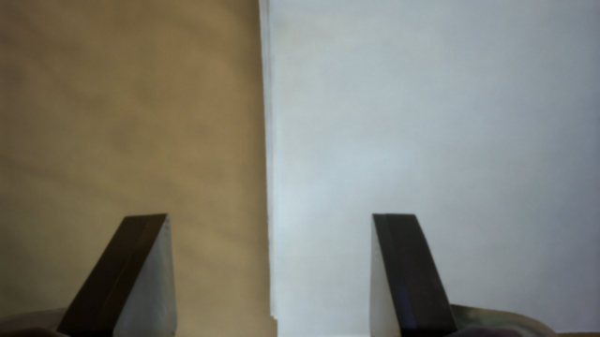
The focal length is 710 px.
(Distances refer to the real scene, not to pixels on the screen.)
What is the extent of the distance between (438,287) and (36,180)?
16.4 cm

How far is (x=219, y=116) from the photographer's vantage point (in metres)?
0.208

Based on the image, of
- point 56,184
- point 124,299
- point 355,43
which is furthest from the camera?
point 56,184

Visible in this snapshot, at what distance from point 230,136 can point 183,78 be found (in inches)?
0.89

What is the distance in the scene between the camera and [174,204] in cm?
22.5

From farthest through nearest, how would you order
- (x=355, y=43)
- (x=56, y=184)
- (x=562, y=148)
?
1. (x=56, y=184)
2. (x=562, y=148)
3. (x=355, y=43)

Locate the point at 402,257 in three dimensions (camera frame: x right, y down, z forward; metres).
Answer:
(0.014, 0.012, 0.097)

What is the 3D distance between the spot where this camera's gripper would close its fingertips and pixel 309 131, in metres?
0.068

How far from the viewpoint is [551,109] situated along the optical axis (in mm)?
185

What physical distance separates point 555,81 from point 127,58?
11.5cm

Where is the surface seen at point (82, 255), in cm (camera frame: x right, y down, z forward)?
(-7.2, 2.9, 23.5)

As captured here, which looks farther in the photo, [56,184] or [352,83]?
[56,184]

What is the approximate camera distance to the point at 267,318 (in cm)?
25.1

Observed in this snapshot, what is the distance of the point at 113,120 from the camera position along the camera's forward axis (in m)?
0.209

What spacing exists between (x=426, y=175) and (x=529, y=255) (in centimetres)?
4.8

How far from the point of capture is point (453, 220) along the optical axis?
205 millimetres

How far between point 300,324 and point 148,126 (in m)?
0.077

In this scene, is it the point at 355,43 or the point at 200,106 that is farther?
the point at 200,106

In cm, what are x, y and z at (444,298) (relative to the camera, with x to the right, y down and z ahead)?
(1.8, 1.6, 8.6)

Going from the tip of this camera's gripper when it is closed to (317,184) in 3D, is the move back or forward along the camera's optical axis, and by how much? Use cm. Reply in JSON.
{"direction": "forward", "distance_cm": 7.4}

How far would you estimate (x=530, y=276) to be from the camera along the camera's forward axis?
0.220 metres

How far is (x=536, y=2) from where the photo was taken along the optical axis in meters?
0.168

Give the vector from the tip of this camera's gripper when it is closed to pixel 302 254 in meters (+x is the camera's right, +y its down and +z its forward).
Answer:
(0.005, 0.008, 0.089)

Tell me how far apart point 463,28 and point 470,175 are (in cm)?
4.4

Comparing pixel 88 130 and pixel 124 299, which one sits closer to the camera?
pixel 124 299

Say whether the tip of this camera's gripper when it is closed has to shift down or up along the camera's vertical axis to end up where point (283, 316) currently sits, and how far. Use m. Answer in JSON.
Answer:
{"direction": "down", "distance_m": 0.030}

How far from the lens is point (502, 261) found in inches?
8.50
